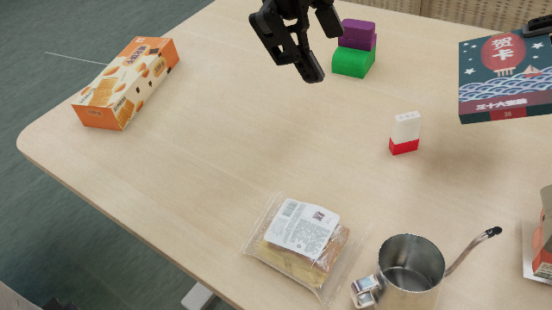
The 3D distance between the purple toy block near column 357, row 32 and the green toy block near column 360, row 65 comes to 57 mm.
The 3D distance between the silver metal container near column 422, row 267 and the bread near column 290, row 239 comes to 150 mm.
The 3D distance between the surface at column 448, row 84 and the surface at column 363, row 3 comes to 1090 mm.
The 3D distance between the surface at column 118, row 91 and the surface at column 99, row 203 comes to 210 mm.
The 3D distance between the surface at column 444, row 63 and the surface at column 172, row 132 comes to 503 mm.
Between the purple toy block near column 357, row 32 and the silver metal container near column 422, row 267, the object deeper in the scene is the purple toy block.
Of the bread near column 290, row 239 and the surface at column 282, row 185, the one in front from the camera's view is the bread near column 290, row 239.
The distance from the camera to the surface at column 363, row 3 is 1647 mm.
